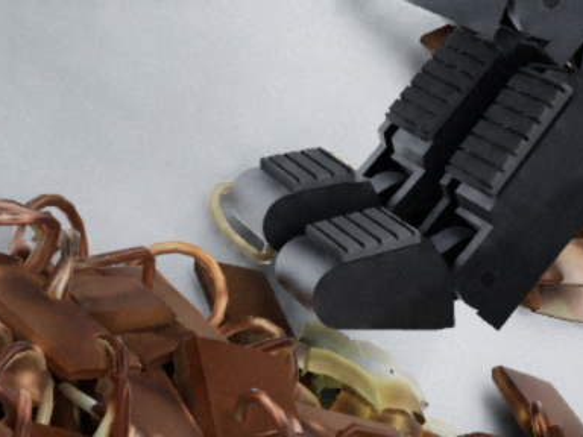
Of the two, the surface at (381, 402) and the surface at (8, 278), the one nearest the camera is the surface at (8, 278).
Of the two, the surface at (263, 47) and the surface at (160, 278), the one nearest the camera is the surface at (160, 278).
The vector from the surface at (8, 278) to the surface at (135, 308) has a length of 0.024 m.
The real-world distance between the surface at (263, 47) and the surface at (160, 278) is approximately 0.113 m.
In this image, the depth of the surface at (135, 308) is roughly 0.324 m.
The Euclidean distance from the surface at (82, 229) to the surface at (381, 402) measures 0.068 m.
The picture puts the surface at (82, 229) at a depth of 0.343 m.
